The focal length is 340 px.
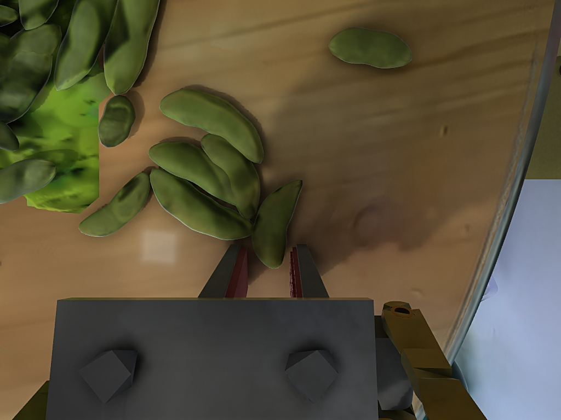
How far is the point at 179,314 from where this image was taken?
0.03 metres

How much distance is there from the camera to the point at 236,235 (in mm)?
151

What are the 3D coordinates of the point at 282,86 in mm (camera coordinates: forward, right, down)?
(141, 1, -51)

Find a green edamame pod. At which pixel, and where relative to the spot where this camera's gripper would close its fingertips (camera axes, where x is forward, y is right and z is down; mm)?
[265,246], offset (-7, -1, -12)

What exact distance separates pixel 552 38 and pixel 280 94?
0.11 metres

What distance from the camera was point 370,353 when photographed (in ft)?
0.09

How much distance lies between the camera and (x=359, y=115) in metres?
0.14

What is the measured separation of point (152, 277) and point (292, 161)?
0.285 ft

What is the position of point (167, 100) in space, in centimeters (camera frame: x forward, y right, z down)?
(13.6, -4.5, -4.4)

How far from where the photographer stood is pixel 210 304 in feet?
0.10

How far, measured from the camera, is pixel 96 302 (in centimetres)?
2.9

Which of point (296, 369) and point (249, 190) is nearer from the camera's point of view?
point (296, 369)

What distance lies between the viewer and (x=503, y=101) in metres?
0.14

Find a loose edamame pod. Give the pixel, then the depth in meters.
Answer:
(187, 111), 0.135 meters

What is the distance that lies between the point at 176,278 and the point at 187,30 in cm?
10.8

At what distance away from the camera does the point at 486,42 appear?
137 mm

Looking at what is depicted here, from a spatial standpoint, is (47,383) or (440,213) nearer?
(47,383)

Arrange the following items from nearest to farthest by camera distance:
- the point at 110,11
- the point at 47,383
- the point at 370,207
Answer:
the point at 47,383 → the point at 110,11 → the point at 370,207

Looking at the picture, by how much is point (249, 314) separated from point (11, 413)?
233 millimetres
